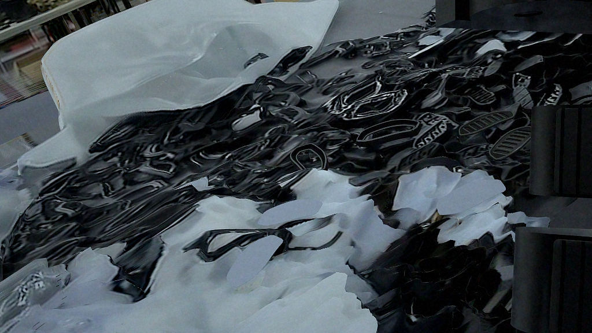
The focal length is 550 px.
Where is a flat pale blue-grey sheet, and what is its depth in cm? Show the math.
Position in the image: (460, 198)
Edge pixels: (437, 211), (500, 180)
Size in the image = sqrt((500 - 437)^2 + (211 - 180)^2) = 70 px
Physical size ≈ 5.6 cm
Distance = focal length * physical size / size in the image = 550 * 5.6 / 70 = 44.0 cm
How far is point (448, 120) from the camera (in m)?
0.534
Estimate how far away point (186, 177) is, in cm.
64.8
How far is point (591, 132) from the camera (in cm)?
12.8
